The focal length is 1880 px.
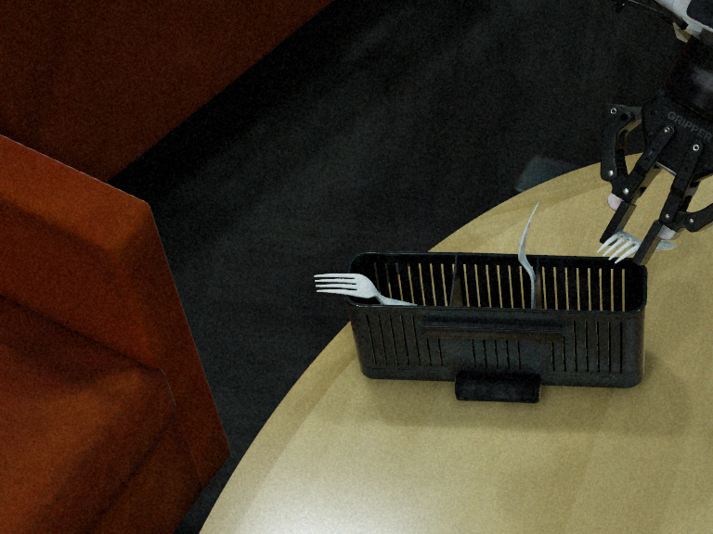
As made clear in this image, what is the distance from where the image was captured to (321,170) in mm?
2632

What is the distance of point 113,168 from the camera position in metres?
2.44

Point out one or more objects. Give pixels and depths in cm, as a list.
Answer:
- white fork [522, 245]: 163.5 cm
- black utensil holder [503, 350]: 165.9 cm

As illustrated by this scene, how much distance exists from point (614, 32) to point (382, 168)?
1.346 feet

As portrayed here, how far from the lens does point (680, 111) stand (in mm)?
1422

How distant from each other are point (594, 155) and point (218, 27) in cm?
55.1

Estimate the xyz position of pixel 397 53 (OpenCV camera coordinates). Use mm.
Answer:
(61, -314, 2760)

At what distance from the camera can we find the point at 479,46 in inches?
108.21

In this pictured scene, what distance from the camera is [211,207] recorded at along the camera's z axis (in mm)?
2612

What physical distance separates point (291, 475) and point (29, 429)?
0.34m

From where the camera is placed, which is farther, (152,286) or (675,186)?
(152,286)

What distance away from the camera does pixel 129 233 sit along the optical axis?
5.846 ft

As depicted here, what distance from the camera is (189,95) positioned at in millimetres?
2473

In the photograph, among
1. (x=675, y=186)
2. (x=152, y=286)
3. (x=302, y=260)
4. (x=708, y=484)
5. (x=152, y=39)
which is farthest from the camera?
(x=302, y=260)

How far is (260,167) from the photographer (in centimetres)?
264.9

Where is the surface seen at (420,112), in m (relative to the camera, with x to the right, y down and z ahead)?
(0.091, -0.220, 2.679)

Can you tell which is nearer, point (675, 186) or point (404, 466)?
point (675, 186)

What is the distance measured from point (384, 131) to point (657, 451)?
110.8 cm
